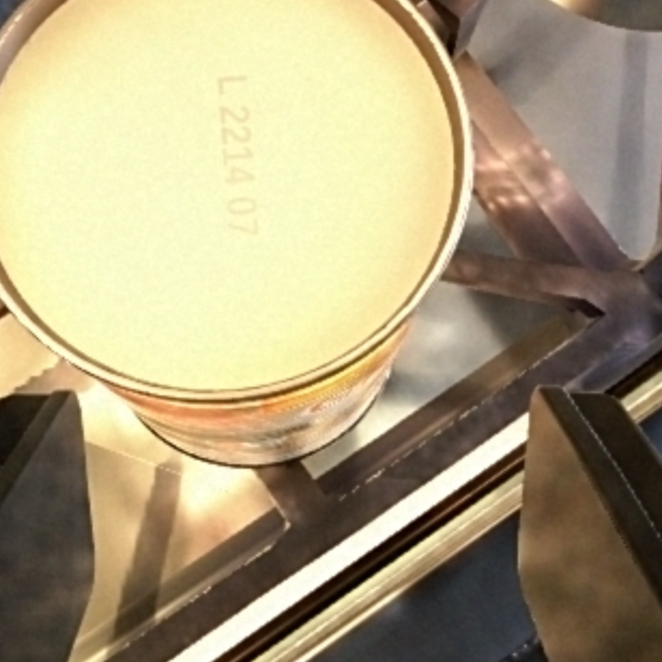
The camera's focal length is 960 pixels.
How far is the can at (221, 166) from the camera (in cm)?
14.5
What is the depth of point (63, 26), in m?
0.148
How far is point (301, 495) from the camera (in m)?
0.234
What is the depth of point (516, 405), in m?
0.241
